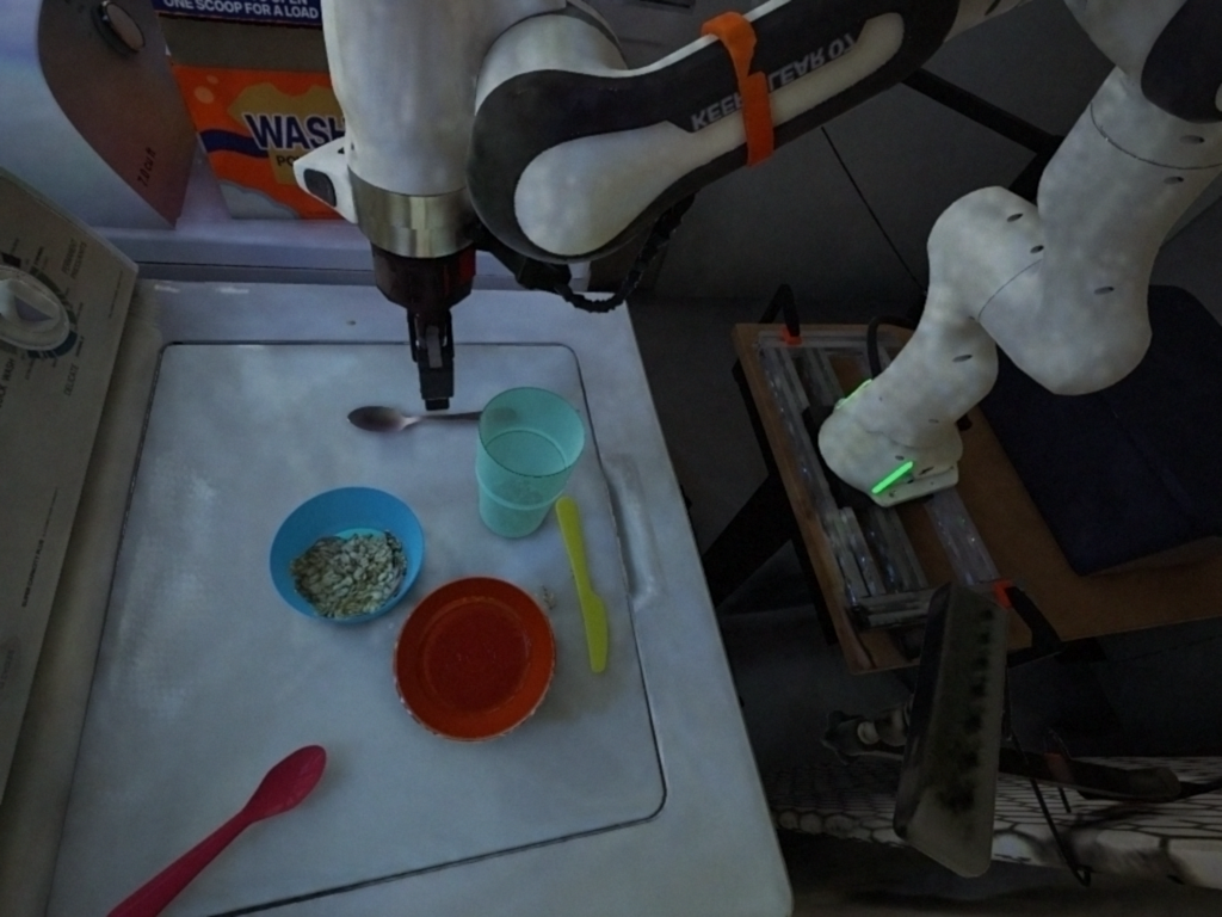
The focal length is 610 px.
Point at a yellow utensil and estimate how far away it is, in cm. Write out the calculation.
Location: (592, 619)
Endpoints: (566, 496), (604, 667)
Span in the image = sqrt((604 - 566)**2 + (667 - 496)**2) = 175 px
Physical span ~ 17.0 cm
Distance = focal length * physical span / span in the image = 610 * 17.0 / 175 = 59.3 cm
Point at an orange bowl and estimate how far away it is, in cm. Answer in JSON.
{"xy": [470, 672], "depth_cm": 50.6}
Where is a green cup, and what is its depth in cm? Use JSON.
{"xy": [532, 455], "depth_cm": 59.0}
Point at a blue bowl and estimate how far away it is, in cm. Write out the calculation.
Location: (381, 505)
Endpoints: (283, 522), (410, 585)
Span in the image = sqrt((410 - 283)**2 + (585 - 522)**2) = 142 px
Physical span ~ 11.7 cm
Distance = focal length * physical span / span in the image = 610 * 11.7 / 142 = 50.3 cm
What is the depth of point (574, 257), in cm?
33.8
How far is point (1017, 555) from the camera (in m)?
0.95
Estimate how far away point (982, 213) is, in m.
0.65
